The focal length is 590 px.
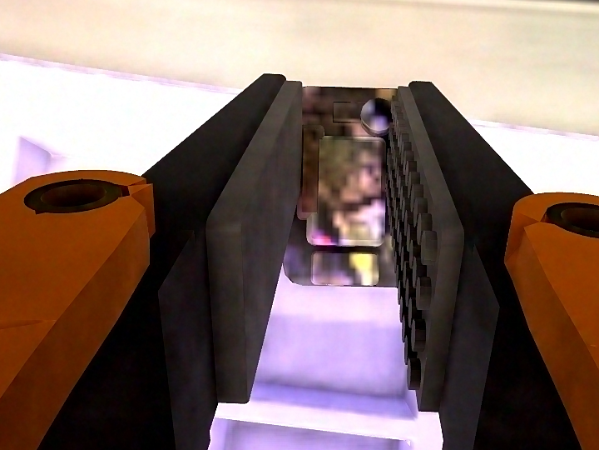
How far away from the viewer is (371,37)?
0.157 metres

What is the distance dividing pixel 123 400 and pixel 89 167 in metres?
0.126

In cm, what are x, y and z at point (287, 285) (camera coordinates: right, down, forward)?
(-0.3, 1.6, 15.1)

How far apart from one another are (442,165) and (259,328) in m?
0.027

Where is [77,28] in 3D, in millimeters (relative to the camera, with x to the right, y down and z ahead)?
(-58, -51, 163)

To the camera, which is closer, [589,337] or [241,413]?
[589,337]

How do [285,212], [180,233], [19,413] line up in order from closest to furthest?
[19,413]
[180,233]
[285,212]

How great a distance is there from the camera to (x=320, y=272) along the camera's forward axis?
4.42 inches

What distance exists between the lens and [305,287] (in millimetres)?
151

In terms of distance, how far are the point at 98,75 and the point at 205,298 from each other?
111mm

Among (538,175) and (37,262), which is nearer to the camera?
(37,262)

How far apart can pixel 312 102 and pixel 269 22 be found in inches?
2.00

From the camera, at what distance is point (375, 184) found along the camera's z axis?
11.2cm

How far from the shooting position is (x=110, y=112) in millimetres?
145

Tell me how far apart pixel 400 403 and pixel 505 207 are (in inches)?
4.02

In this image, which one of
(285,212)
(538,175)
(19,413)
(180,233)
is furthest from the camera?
(538,175)

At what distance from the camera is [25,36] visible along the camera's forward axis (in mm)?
164

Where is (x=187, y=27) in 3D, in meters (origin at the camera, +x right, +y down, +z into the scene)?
(-0.029, -0.052, 0.161)

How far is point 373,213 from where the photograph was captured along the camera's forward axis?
111 millimetres

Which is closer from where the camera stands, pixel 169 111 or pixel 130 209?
pixel 130 209

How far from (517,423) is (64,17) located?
161 mm

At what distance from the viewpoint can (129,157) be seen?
15.2cm

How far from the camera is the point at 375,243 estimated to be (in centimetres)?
11.1
